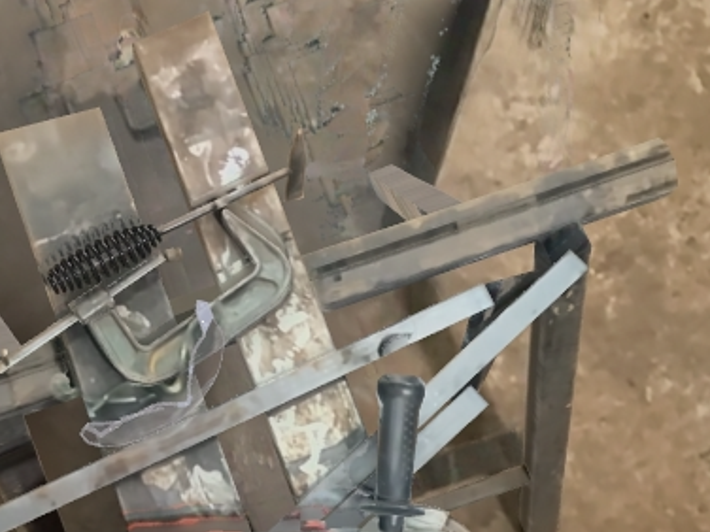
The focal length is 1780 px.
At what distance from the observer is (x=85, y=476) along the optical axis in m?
1.479

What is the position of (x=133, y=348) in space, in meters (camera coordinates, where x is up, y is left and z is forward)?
(-0.069, 0.185, 1.492)

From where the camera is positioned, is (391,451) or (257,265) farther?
(257,265)

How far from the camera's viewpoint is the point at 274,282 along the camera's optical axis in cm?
151.6

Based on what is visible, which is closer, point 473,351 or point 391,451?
point 391,451

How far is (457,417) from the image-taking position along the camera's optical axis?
1.520m

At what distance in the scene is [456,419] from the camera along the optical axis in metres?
1.520

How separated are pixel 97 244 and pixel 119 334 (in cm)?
8.1

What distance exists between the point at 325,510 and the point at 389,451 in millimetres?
102

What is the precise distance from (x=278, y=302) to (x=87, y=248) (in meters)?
0.167

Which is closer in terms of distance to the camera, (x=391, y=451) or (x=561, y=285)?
(x=391, y=451)

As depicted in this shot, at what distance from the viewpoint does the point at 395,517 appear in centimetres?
142.1

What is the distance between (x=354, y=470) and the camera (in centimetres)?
150.2

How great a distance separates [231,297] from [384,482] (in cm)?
21.2

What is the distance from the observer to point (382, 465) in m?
1.427

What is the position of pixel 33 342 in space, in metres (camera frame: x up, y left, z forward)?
(-0.064, 0.269, 1.490)

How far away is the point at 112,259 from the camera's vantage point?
1.494 m
